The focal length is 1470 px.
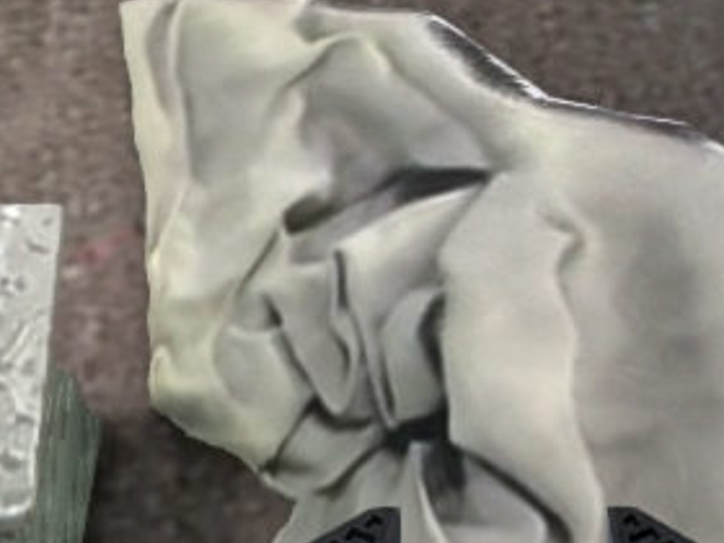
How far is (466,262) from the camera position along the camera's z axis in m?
0.36

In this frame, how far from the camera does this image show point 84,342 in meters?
0.41

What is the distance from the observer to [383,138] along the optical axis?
15.35 inches

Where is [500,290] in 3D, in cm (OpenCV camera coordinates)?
(3.3, 0.5, 35.2)

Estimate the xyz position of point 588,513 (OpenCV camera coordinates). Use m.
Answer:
(0.051, 0.054, 0.331)

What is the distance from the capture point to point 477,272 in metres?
0.36

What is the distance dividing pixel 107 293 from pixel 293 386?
0.07m

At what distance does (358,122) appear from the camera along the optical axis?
1.295 feet

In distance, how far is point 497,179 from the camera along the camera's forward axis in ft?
1.22

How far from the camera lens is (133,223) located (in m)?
0.42

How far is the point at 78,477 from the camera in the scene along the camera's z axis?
0.38m

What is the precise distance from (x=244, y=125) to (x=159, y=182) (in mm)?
29

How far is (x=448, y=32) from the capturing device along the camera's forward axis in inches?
16.51

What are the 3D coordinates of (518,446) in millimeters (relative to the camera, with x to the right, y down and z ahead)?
(35, 39, 334)

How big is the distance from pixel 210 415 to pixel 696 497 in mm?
124
